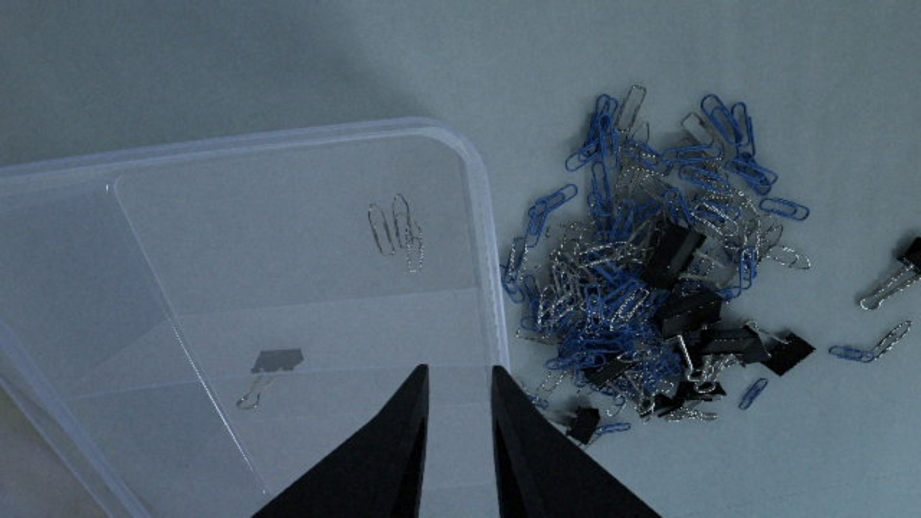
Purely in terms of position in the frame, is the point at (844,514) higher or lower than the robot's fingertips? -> In the frame, the point at (844,514) appears lower than the robot's fingertips.
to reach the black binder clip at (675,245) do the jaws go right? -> yes
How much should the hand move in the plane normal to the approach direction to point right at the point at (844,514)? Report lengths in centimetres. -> The gripper should go 30.9cm to the right and 22.6cm down.
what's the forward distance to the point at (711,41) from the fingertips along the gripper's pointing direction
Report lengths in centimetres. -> That'd be 9.6cm.
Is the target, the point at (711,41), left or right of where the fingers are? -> The answer is right.
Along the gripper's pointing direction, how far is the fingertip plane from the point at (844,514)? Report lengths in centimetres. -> The point at (844,514): 9.5cm.
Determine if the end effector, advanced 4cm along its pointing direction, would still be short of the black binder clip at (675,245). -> yes
